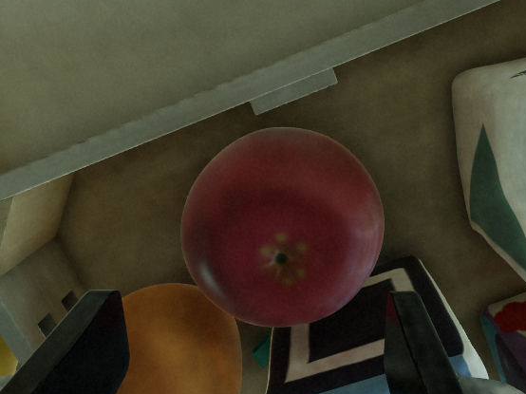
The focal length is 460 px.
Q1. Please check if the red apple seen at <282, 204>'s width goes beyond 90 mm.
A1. Nope

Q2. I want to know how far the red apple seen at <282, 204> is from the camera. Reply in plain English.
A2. Seen from the camera, the red apple seen at <282, 204> lies at a depth of 148 mm.

